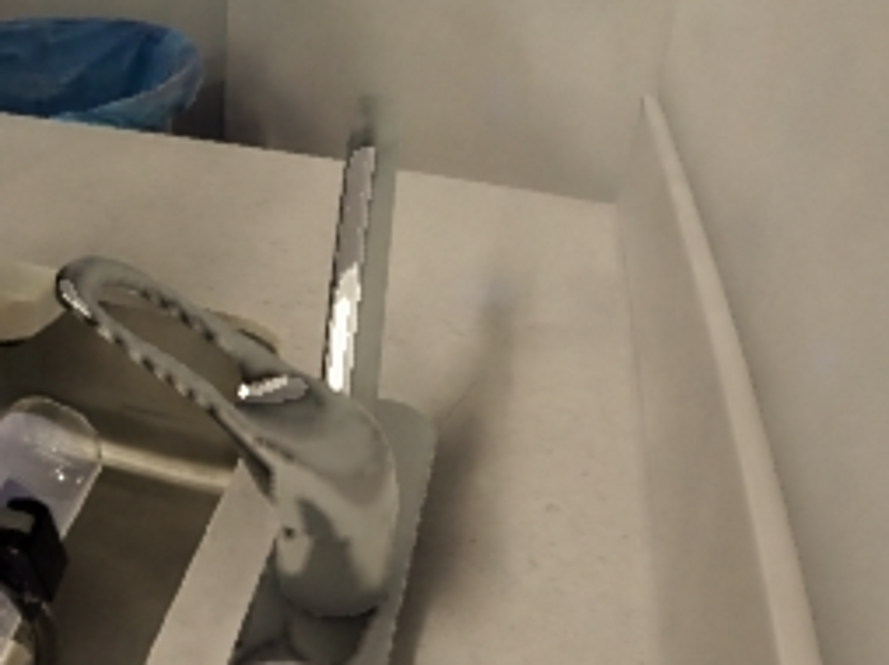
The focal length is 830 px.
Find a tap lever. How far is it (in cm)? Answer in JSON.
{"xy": [306, 418], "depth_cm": 26.6}
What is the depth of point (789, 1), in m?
0.339
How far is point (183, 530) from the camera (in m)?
0.524
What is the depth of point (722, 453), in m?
0.299
